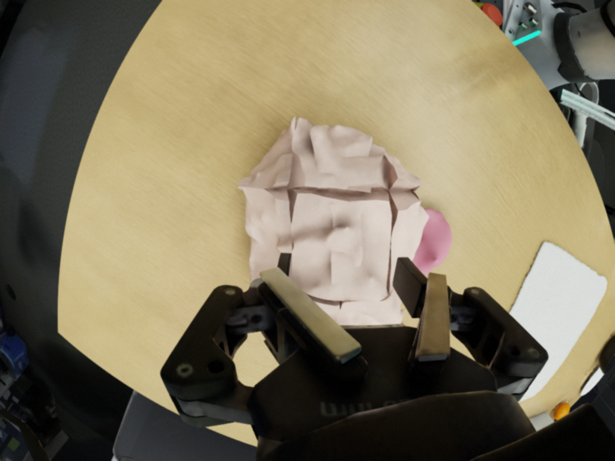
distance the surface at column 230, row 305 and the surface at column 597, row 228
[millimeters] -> roughly 666 mm
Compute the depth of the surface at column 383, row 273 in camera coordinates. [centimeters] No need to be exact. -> I'd estimate 20 cm.
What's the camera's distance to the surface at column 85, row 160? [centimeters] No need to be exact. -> Close to 28 cm.
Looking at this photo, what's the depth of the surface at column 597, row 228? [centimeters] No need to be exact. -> It's 32 cm away.
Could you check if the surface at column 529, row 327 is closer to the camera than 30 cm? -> no
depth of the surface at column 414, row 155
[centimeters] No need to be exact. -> It's about 29 cm away.
